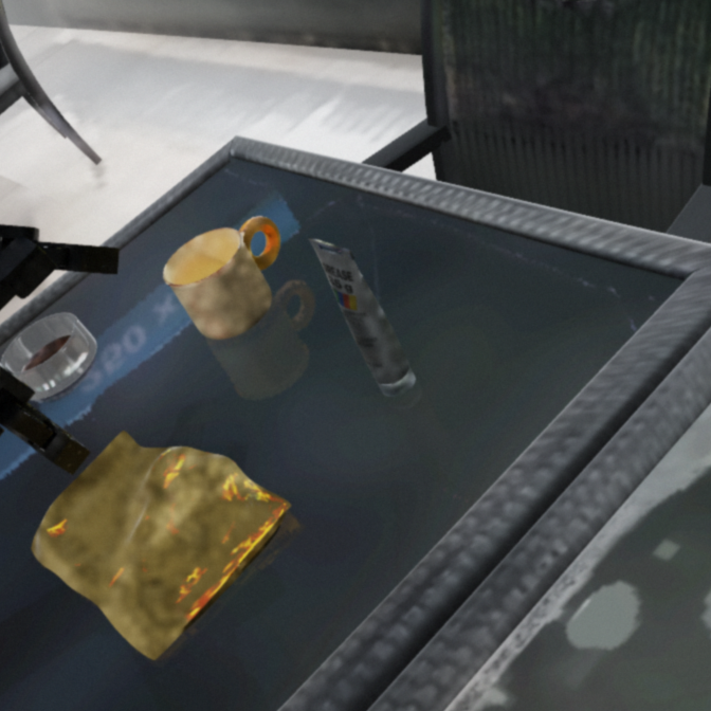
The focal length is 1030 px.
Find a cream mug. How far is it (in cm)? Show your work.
Location: (202, 274)
Endpoints: (206, 232), (264, 316)
Span in pixels = √((264 - 206)² + (316 - 232)²) = 102 px
Actual span ≈ 11.3 cm
Distance from the camera = focal length · actual span / span in pixels = 1030 · 11.3 / 102 = 114.1 cm
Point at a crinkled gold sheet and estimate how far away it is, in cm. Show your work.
Location: (149, 587)
Endpoints: (91, 600), (222, 455)
Span in pixels = √((222 - 91)² + (600 - 455)²) = 195 px
Actual span ≈ 16.6 cm
Distance from the camera = focal length · actual span / span in pixels = 1030 · 16.6 / 195 = 87.7 cm
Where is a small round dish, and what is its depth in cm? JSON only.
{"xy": [65, 356], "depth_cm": 115.7}
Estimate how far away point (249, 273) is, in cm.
107.0
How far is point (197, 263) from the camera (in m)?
1.128
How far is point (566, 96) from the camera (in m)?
1.239
